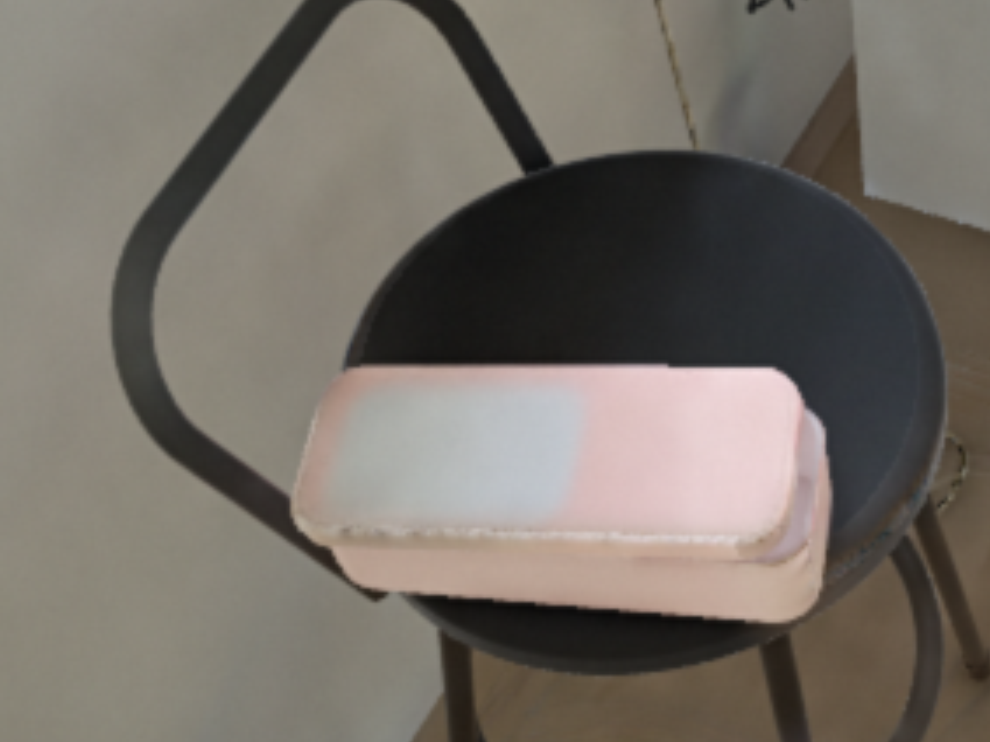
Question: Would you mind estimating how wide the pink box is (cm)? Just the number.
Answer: 10.1

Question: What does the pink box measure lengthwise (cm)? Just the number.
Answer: 22.0

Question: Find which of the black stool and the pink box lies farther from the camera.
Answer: black stool

